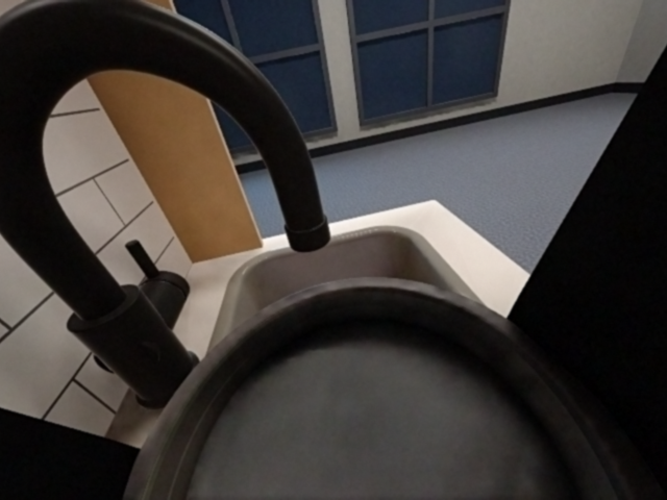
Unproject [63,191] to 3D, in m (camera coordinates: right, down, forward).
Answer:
(-0.152, -0.033, 0.152)

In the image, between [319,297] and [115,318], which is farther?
[115,318]

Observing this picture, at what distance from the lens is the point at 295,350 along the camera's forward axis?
6.1cm

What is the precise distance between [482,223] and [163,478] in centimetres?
154.9

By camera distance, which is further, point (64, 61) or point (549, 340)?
point (64, 61)

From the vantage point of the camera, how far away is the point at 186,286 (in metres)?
0.18

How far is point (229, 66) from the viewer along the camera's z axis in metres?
0.09

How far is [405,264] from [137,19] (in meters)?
0.23

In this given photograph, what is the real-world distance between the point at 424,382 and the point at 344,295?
2.3 cm

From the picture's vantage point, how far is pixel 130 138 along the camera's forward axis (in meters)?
0.21

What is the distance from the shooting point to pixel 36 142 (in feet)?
0.31

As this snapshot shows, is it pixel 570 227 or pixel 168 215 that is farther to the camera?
pixel 168 215

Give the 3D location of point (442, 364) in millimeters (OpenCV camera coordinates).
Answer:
(21, 22, 52)

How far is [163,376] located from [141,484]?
13.1cm

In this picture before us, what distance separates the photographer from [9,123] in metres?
0.08

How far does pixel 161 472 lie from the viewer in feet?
0.13

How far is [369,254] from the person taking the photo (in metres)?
0.27
